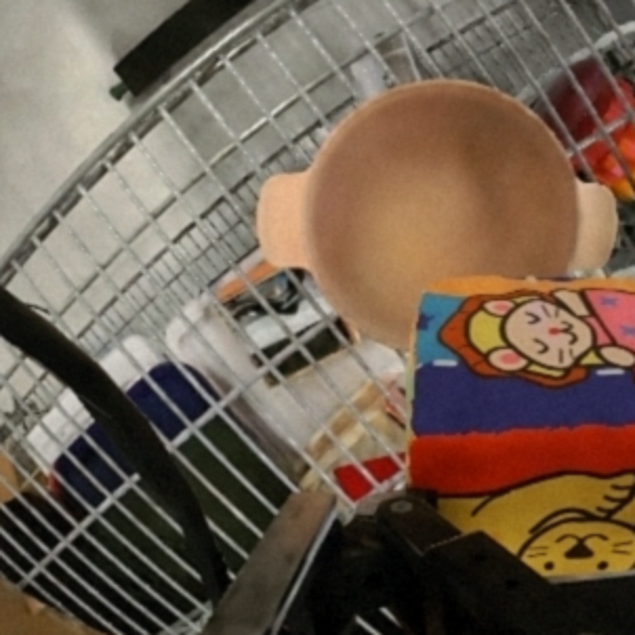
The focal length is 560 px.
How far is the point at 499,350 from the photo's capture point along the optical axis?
13.4cm

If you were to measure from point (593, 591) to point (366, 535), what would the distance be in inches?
1.95

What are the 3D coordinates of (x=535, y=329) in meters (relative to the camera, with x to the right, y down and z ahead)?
(0.058, 0.002, 0.142)

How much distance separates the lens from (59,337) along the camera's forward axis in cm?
6.8

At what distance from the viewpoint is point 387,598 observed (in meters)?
0.11

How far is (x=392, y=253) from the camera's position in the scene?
0.28 meters

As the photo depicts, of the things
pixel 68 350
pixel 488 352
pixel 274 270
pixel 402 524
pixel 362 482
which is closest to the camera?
pixel 68 350

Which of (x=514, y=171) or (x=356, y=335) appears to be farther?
(x=356, y=335)

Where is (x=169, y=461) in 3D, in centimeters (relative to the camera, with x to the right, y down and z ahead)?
(-2.4, 2.2, 8.5)

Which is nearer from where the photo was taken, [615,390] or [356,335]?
[615,390]

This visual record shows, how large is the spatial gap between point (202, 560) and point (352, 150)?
0.21 m

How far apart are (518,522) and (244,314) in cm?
55.8

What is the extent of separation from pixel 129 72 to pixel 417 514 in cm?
95.5

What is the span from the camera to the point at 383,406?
663 mm

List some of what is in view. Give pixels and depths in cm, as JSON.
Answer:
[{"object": "bowl", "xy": [415, 219], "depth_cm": 27.9}]

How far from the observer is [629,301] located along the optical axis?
0.15m

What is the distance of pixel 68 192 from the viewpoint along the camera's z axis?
285mm

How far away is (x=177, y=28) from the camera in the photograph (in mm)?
847
